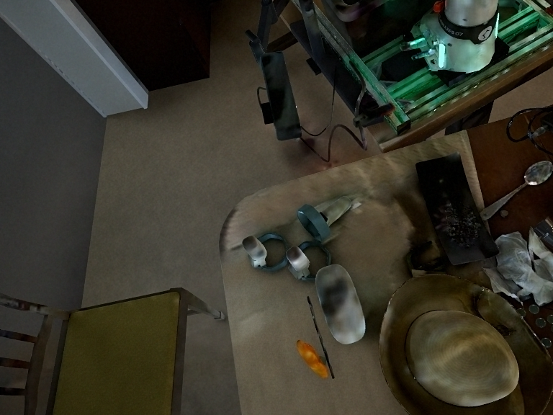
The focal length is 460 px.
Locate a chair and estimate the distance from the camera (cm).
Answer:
(113, 369), 145.3 cm

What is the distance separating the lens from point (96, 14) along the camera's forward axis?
6.745 ft

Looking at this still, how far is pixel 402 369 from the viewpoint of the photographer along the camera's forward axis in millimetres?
898

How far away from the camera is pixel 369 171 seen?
114.6cm

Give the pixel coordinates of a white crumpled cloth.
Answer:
[511, 269]

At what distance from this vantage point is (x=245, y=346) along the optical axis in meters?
1.047

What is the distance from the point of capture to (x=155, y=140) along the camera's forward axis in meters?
2.391

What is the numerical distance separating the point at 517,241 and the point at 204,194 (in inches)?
58.56

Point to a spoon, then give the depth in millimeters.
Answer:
[544,172], 1027 millimeters

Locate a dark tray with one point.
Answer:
(450,226)

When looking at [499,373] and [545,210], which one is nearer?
[499,373]

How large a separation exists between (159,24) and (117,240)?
3.390 feet

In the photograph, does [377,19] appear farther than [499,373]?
Yes

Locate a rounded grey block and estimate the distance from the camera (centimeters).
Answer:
(340, 303), 94.4 centimeters

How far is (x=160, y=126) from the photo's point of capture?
2.420 metres

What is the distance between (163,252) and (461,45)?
4.996ft

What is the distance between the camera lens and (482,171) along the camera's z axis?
1074 mm

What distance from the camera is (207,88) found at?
2439 mm

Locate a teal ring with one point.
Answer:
(315, 220)

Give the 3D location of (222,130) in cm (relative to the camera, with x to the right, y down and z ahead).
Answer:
(-27.3, -38.9, 230.2)

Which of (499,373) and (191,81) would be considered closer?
(499,373)

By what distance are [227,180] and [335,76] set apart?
102.1cm

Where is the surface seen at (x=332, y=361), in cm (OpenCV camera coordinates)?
(12.0, 33.1, 98.6)
